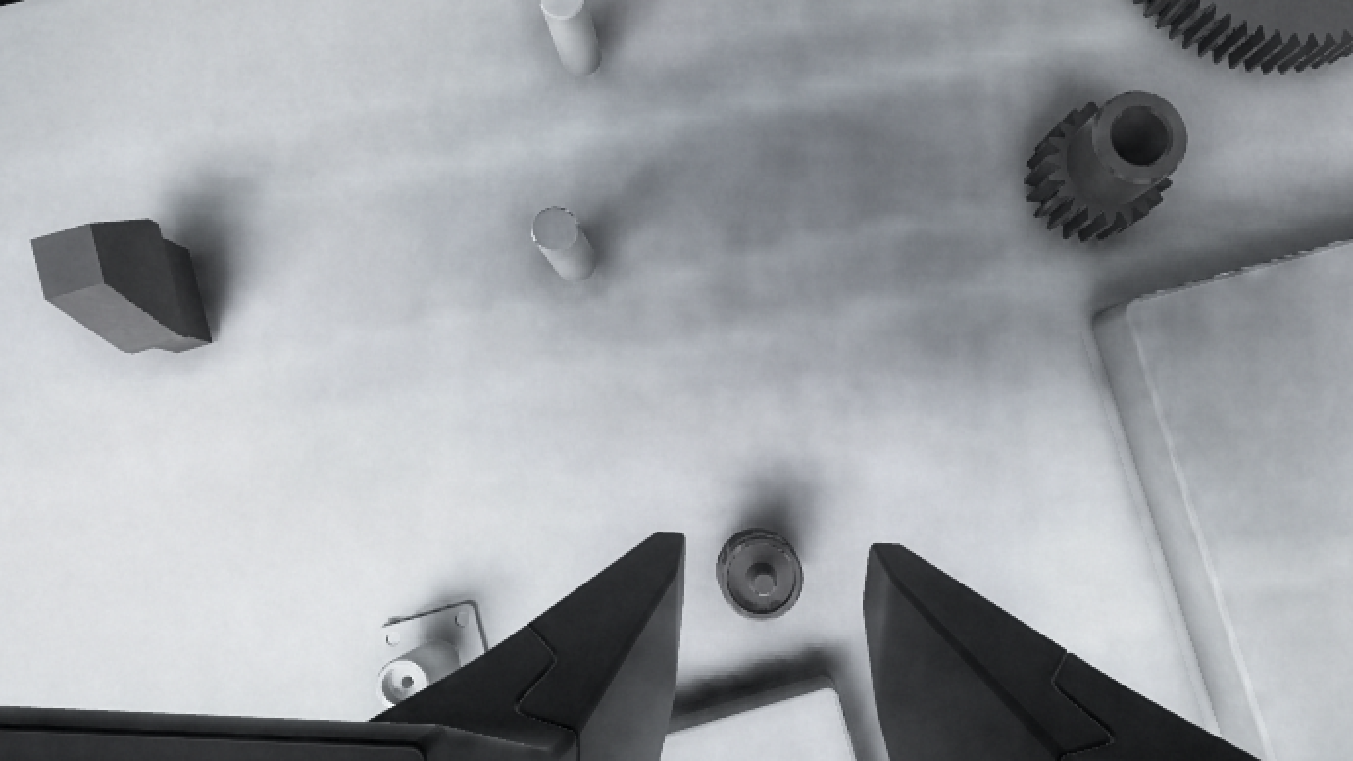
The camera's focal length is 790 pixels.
**the small round grey fitting, width
(Unit: centimeters) Return JSON.**
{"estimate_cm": 1.3}

**How far off is the small grey block at <104, 295> from whoever took this picture? (Unit: centimeters) Return JSON.**
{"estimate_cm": 12.1}

**Distance of the small grey gear at <1102, 157> from the lens? (Unit: centimeters) Return JSON.**
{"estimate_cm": 12.8}

**What's the depth of the small round grey fitting in this frame? (Unit: centimeters) Return JSON.**
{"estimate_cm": 12.9}

